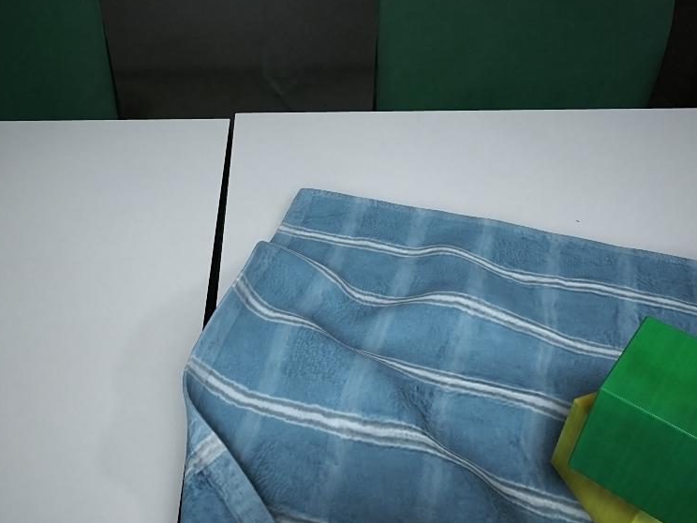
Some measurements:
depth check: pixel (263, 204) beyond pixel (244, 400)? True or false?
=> True
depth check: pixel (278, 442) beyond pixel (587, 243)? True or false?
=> False
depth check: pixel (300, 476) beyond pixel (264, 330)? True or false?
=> False
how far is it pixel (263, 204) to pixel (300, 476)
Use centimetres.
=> 24 centimetres
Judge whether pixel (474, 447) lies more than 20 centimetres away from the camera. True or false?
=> True
